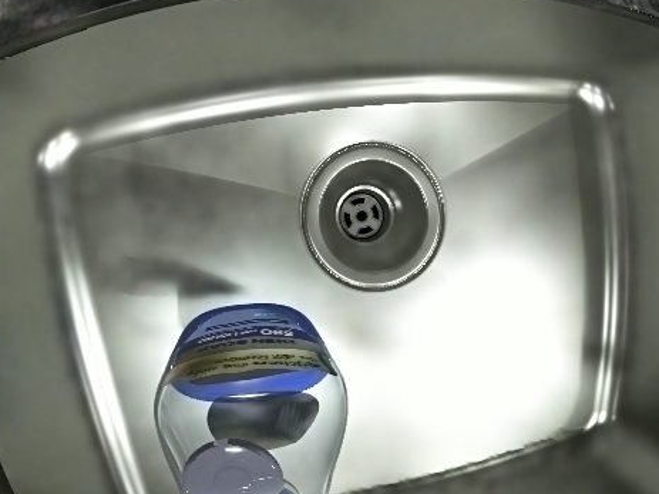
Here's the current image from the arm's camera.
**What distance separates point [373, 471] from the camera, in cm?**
approx. 34.4 centimeters

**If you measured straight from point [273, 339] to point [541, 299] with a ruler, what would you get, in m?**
approx. 0.262 meters

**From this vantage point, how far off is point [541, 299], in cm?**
approx. 36.1 centimeters

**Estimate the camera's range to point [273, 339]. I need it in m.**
approx. 0.234 meters

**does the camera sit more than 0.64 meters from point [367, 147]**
no

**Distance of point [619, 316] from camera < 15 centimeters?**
no

